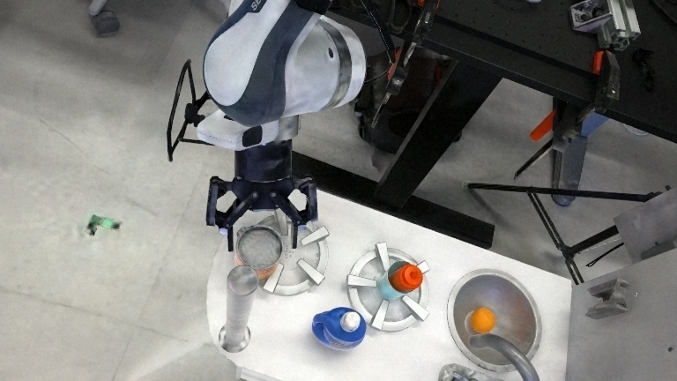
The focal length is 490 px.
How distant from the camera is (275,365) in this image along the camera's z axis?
0.704 meters

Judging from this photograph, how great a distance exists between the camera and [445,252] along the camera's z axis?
82.7cm

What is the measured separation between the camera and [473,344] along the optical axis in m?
0.669

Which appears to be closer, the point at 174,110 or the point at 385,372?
the point at 174,110

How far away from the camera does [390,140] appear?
1.362 meters

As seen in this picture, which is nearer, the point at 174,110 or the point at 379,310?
the point at 174,110

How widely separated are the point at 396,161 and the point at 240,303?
74.8 cm

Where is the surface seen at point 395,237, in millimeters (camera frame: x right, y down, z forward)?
(95, 79, 820)

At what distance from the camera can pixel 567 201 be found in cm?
143.9

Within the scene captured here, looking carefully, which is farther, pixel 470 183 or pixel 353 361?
pixel 470 183

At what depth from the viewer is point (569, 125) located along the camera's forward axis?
0.703m

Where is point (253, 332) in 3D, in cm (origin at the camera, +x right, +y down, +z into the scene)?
(-12.4, 20.7, 71.6)

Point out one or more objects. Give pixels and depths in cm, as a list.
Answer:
- orange sphere [478,319]: 82.0 cm
- blue bottle [343,340]: 65.0 cm
- office chair [98,11]: 131.8 cm
- faucet [526,366]: 60.3 cm

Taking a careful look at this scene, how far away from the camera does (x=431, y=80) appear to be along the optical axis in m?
1.423

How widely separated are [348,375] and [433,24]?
51.6 cm

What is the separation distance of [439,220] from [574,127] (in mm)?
642

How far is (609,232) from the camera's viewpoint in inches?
45.71

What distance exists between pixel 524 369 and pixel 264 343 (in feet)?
1.154
